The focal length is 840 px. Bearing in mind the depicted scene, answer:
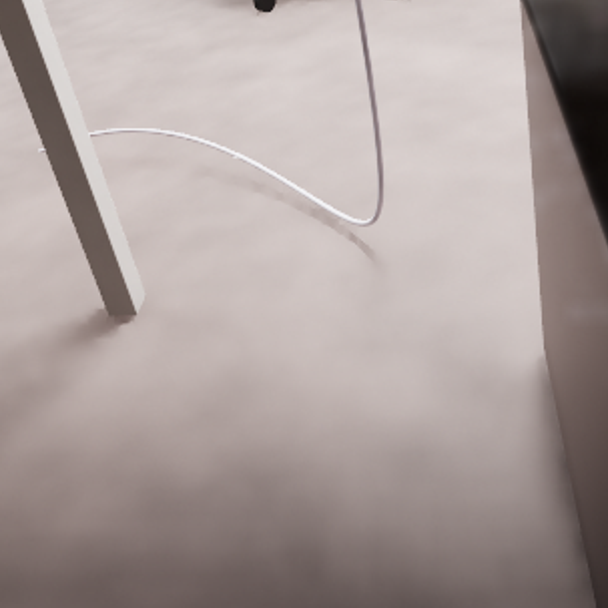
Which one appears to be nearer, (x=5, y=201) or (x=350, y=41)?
(x=5, y=201)

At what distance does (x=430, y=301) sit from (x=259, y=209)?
37.4 cm

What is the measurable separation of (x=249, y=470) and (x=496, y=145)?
71.4 cm

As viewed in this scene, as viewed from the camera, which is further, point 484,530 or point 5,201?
point 5,201

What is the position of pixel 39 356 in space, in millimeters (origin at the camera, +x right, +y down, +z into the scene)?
(-361, 69, 1142)

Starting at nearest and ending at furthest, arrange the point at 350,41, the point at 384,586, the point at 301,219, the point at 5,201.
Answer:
the point at 384,586, the point at 301,219, the point at 5,201, the point at 350,41

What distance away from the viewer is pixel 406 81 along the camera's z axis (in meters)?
1.617

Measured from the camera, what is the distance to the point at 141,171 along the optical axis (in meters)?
1.527

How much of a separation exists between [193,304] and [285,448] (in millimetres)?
312

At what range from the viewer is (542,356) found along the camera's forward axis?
97.3 centimetres

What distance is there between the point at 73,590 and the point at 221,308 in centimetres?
42.5

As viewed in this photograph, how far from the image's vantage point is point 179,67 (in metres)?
1.927

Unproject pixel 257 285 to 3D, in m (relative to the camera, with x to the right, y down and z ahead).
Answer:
(-0.066, -0.028, 1.176)

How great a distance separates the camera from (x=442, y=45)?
67.90 inches

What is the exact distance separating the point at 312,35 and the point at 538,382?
1234mm

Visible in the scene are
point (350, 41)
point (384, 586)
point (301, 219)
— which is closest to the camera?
point (384, 586)

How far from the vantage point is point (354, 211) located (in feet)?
4.200

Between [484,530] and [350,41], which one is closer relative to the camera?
[484,530]

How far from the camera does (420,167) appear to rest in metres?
1.347

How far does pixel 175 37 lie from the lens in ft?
6.926

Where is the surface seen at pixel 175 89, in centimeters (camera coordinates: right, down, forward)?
(-28.7, -47.9, 182.0)

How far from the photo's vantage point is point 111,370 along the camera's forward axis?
1091mm

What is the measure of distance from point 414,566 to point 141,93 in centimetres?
134.2
